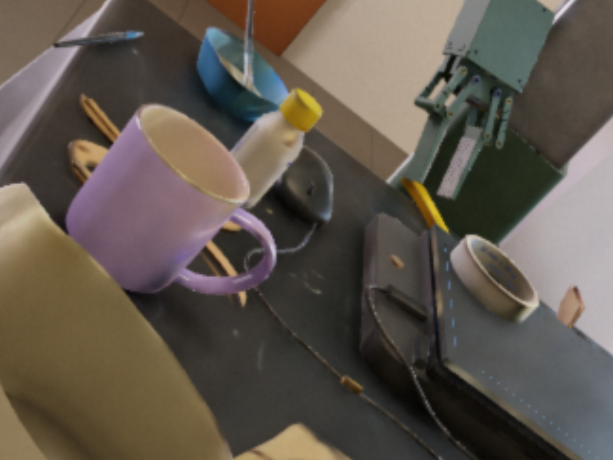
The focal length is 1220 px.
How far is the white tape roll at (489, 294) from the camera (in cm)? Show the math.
Physical size ≈ 8.6 cm
Edges: (458, 244), (528, 313)
Apparent size = √((528 − 458)² + (313 − 244)²) = 98 px
Distance = focal length × physical size / apparent size = 1220 × 8.6 / 98 = 107.1 cm
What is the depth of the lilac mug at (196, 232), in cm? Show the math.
Physical size ≈ 12.9 cm
Edges: (100, 160), (261, 281)
Apparent size = √((261 − 100)² + (281 − 160)²) = 201 px
Distance = focal length × physical size / apparent size = 1220 × 12.9 / 201 = 78.3 cm
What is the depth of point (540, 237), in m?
3.06
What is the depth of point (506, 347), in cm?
101.4
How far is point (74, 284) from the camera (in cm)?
59.5
